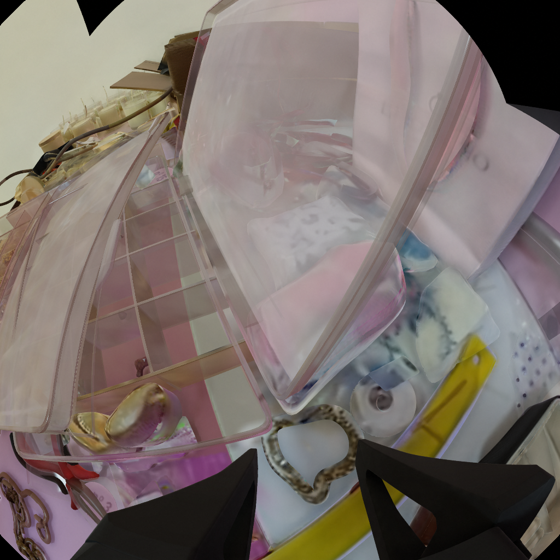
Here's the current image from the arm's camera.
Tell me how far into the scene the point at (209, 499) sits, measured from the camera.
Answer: 1.6 inches
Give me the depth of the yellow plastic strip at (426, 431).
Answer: 4.7 inches
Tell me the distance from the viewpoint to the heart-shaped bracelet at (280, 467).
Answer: 4.6 inches
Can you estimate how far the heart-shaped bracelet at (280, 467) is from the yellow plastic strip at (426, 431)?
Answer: 3.4 inches
